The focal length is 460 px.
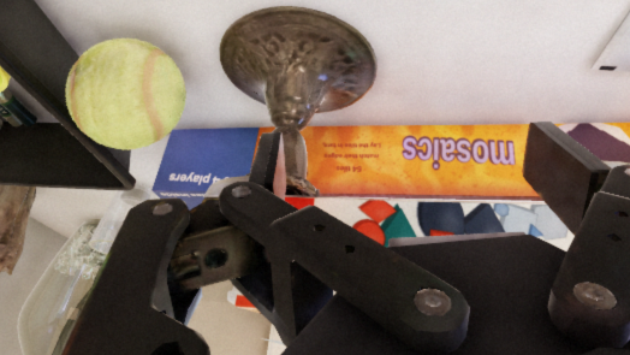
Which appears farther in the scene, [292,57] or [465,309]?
[292,57]

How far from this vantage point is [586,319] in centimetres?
7.1

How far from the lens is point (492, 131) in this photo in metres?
0.300

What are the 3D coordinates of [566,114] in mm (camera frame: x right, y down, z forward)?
(161, -41, 287)

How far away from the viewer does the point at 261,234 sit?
3.99 inches

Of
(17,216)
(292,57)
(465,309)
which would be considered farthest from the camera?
(17,216)

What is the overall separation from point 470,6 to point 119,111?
0.613ft

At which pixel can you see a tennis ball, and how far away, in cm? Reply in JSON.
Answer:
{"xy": [126, 107], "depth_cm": 23.7}

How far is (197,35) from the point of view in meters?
0.259

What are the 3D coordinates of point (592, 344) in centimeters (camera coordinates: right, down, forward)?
(4.2, 2.5, 7.2)

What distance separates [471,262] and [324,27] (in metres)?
0.174

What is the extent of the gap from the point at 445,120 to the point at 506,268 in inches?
9.07

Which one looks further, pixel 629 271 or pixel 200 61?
pixel 200 61

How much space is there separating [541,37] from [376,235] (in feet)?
0.444

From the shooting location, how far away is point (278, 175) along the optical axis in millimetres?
137

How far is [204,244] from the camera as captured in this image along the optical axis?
0.369 feet

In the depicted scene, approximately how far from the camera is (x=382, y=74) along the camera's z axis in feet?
0.890

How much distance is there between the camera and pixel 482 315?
0.265ft

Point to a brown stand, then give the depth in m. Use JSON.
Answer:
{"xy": [299, 80], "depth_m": 0.247}
